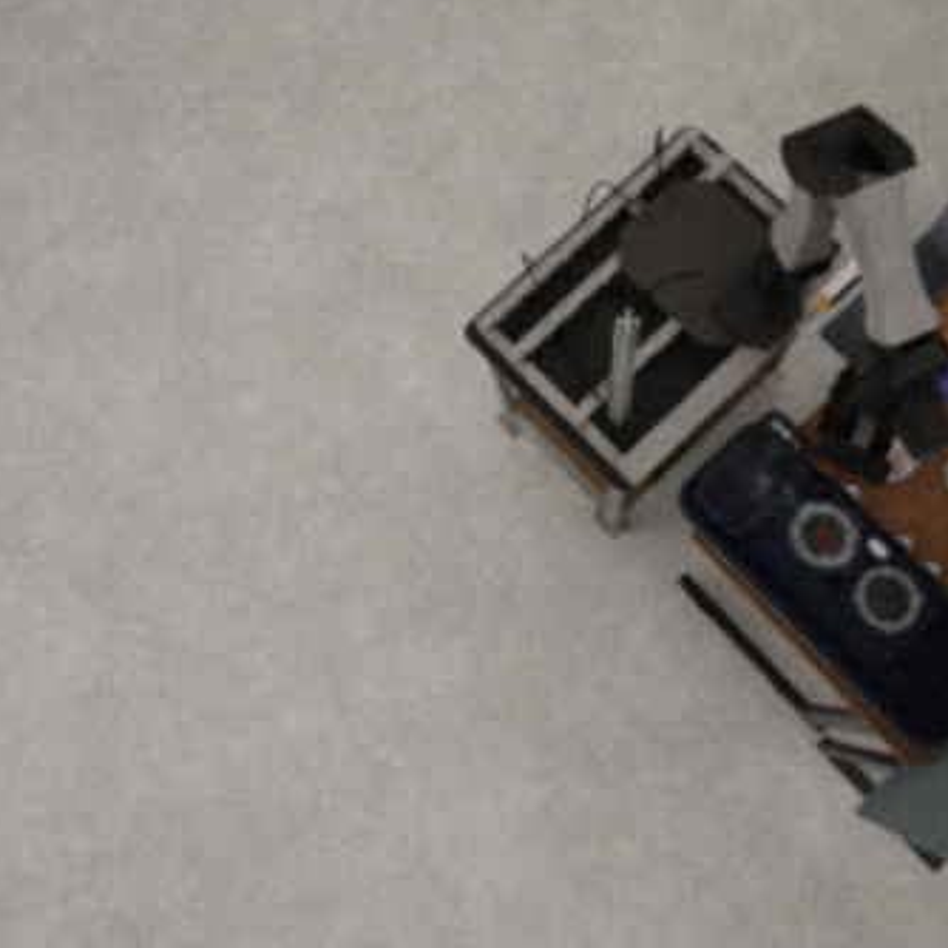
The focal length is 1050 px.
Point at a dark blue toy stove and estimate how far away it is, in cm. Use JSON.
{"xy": [886, 659], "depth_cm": 136.2}
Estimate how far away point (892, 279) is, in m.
1.123
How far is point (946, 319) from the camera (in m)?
1.514
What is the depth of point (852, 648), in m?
1.369
